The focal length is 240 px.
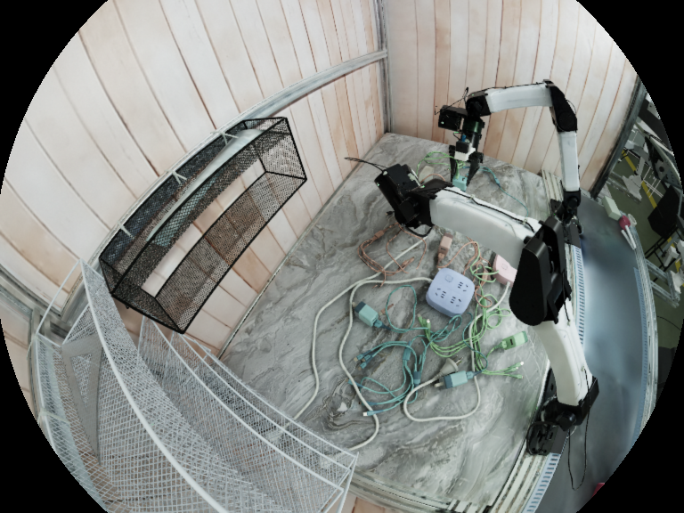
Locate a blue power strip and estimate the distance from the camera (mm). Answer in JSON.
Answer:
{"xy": [441, 293], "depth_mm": 487}

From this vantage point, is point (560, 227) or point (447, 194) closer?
point (560, 227)

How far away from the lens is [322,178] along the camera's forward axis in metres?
0.72

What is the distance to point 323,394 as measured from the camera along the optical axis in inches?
16.97

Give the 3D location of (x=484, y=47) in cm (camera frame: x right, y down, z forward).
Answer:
(51.0, -74.6, 51.0)

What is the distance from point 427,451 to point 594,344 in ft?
1.71

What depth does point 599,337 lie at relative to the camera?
347mm

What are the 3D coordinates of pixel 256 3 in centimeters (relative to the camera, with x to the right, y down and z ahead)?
(-17.8, -52.4, 27.0)

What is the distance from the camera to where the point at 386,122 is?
38.11 inches

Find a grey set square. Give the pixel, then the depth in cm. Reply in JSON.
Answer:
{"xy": [92, 343], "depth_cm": 12.7}

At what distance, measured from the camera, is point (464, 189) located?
0.60 m

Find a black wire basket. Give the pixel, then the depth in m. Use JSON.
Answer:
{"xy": [113, 294], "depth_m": 0.167}

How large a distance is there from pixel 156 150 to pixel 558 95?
824 millimetres

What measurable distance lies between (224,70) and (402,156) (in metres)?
0.69

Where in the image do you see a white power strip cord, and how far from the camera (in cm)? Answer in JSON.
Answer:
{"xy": [452, 366], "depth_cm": 39.6}

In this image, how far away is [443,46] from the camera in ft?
1.93

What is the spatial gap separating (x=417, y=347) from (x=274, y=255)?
1.406ft

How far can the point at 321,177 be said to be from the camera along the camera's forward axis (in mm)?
719

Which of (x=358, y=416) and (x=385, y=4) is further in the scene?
(x=385, y=4)

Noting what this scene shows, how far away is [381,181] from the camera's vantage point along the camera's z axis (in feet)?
1.55

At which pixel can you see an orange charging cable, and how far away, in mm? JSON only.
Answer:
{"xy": [409, 262], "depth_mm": 569}

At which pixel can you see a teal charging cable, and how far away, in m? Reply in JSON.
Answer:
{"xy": [415, 378], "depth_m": 0.414}

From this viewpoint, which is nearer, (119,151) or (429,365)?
(119,151)
